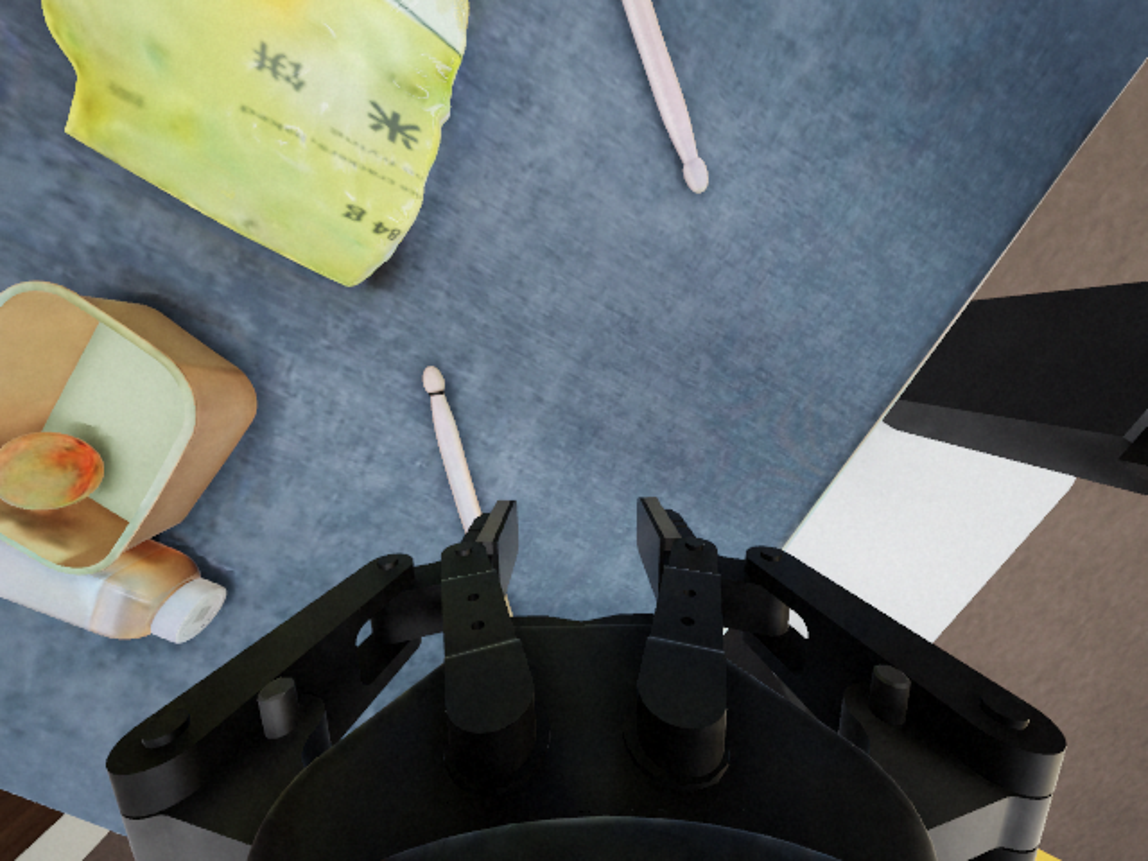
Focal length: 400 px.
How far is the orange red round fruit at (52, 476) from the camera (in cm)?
26.3
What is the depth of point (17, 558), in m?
0.257
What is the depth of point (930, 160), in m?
0.260
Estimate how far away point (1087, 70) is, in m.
0.250
